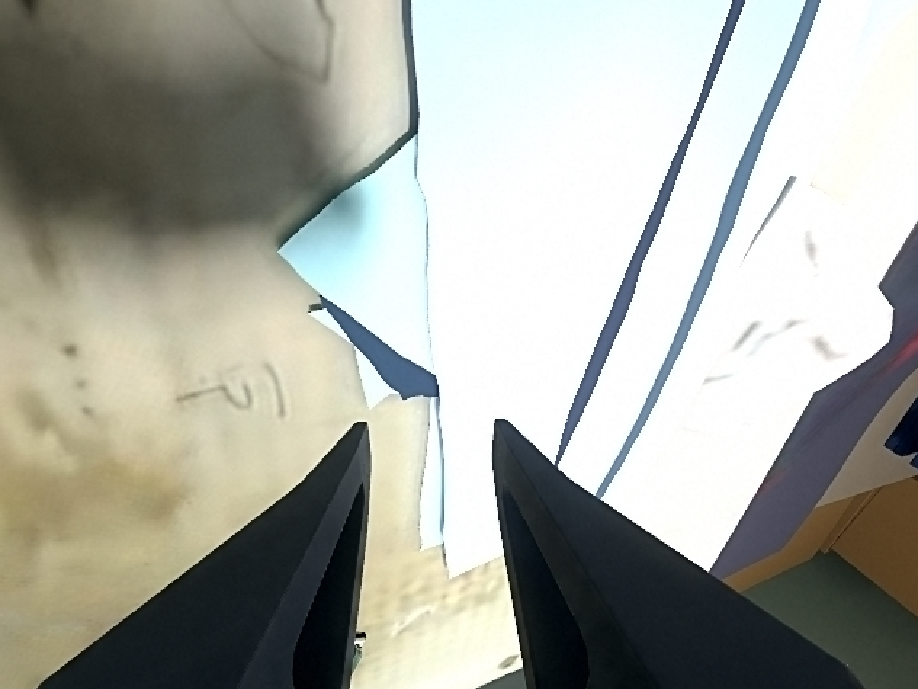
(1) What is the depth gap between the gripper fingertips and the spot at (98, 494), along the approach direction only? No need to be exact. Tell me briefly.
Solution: 0.05 m along the approach axis.
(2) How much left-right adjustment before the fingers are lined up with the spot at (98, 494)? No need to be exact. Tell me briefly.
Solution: Roughly 0.15 m to the left for the spot at (98, 494).
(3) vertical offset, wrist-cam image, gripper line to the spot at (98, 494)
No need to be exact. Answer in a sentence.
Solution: Move 0.08 m down.
